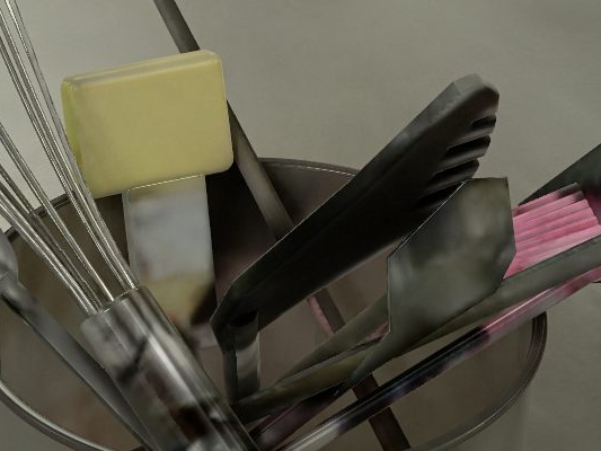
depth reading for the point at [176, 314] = 66.8 cm
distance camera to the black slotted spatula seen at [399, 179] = 55.1 cm
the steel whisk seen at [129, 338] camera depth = 61.3 cm
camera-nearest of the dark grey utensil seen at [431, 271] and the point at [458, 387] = the dark grey utensil seen at [431, 271]
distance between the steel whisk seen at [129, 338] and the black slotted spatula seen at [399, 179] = 10.2 cm
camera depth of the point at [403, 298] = 56.0 cm
